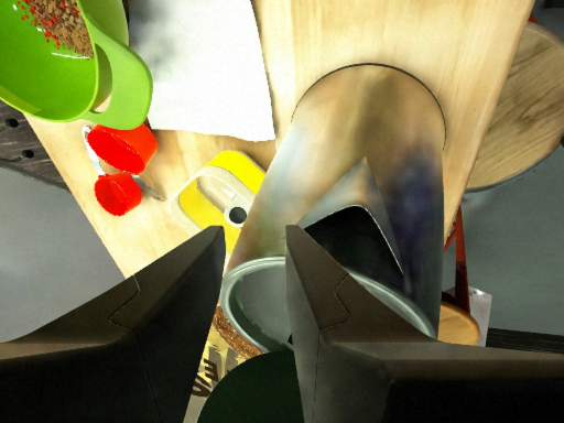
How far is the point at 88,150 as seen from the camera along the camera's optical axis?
1.455ft

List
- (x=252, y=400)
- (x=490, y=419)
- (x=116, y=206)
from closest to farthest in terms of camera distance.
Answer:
(x=490, y=419)
(x=252, y=400)
(x=116, y=206)

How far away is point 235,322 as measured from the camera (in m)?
0.20

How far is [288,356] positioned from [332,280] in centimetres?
16.3

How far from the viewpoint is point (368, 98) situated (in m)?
0.23

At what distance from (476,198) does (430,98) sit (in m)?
1.33

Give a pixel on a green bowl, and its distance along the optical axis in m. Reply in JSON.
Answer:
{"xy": [32, 76], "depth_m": 0.342}

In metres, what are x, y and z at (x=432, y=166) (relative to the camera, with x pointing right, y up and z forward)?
(0.099, 0.029, 0.208)

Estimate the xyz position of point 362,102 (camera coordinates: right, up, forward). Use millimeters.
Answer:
(59, 79, 229)

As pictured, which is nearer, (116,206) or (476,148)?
(476,148)

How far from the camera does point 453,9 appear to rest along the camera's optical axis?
238 mm

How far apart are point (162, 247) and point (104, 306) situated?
1.847 ft

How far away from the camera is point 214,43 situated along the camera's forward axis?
1.002ft

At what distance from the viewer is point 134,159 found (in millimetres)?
430

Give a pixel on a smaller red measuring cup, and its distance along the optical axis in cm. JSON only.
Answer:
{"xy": [114, 193], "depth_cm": 49.9}

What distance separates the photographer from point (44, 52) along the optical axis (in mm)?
347

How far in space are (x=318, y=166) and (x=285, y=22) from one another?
17.3cm

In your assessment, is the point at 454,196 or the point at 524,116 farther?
the point at 524,116

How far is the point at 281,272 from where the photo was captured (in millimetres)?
262
